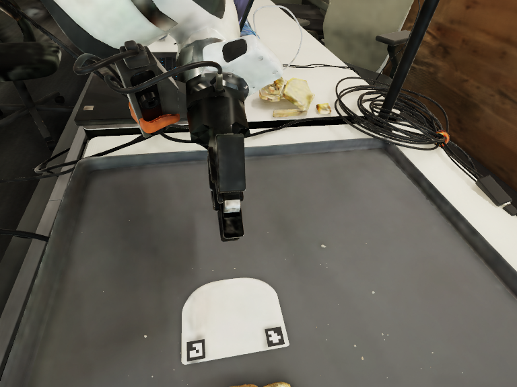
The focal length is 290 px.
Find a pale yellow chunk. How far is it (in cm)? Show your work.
Position in the image: (300, 97)
Edges: (284, 88), (311, 97)
Size in pixels = √((311 − 284)² + (97 − 88)²) = 28 px
Actual size ≈ 6.8 cm
Depth = focal length × actual size / size in pixels = 290 × 6.8 / 28 = 70.4 cm
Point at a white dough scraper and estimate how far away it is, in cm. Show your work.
Position in the image: (206, 330)
Edges: (181, 326), (280, 308)
Size in pixels = √((280 − 181)² + (326 − 308)²) = 101 px
Actual size ≈ 11.7 cm
Depth = focal length × actual size / size in pixels = 290 × 11.7 / 101 = 33.6 cm
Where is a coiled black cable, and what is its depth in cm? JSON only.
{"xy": [438, 136], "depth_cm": 64.7}
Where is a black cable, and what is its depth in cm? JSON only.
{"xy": [43, 164], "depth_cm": 70.0}
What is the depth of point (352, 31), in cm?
155.1
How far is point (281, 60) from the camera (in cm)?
96.9
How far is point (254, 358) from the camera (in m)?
0.314
